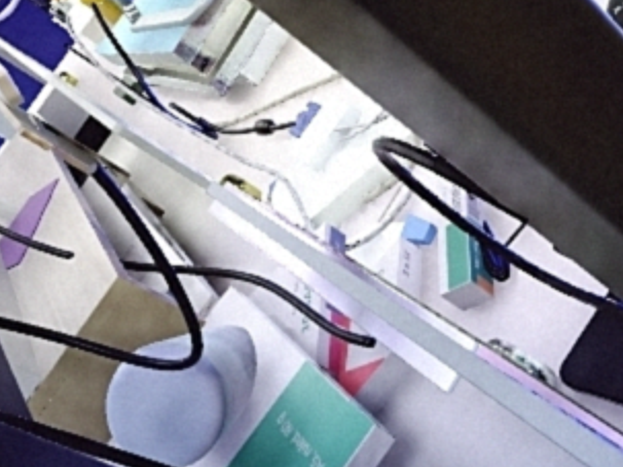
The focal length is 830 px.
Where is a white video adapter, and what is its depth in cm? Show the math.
Position in the image: (334, 114)
Opposite edges: (298, 158), (340, 99)
Apparent size = sqrt((340 - 298)^2 + (158 - 99)^2) = 72 px
Physical size: about 5.6 cm
Distance = focal length * physical size / apparent size = 830 * 5.6 / 72 = 64.6 cm
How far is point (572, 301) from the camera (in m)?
0.421
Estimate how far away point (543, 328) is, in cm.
42.5
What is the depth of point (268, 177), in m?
0.727
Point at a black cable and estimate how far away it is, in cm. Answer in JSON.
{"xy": [436, 163], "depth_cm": 26.3}
